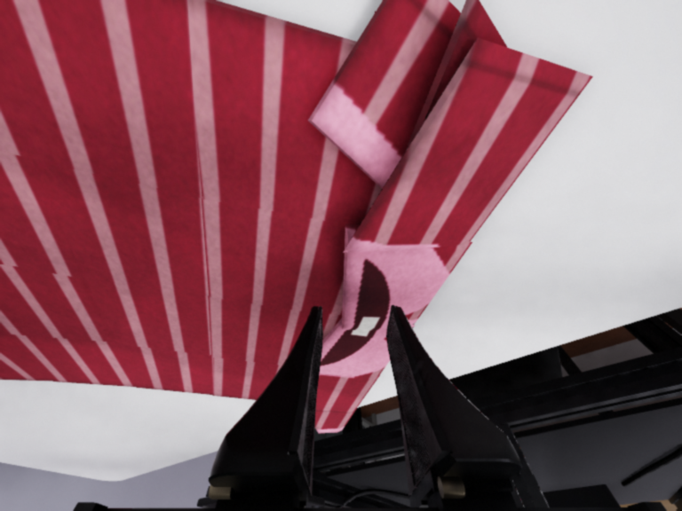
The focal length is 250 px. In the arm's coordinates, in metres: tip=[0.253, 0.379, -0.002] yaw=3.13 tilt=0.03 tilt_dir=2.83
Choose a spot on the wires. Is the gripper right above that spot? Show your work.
Wires: pixel (363, 491)
Spot straight below the gripper: (353, 292)
Offset right in the picture ≈ 0.028 m
Offset up in the picture ≈ -0.447 m
Picture right, in the arm's axes = (cos(yaw), sin(yaw)) = (cos(3.13), sin(3.13)) = (-1.000, 0.012)
Picture up, in the arm's axes = (-sin(yaw), cos(yaw)) = (-0.012, -1.000)
Move = offset right * picture right + offset up * picture up = 0.028 * (-1.000, 0.012) + (-0.447) * (-0.012, -1.000) = (-0.023, 0.447) m
Goal = tip + move = (0.253, 0.379) + (-0.023, 0.447) = (0.230, 0.826) m
Distance to move = sqrt((-0.023)^2 + 0.447^2) = 0.448 m
Lined up (within 0.02 m)? 0.448 >= 0.02, so no
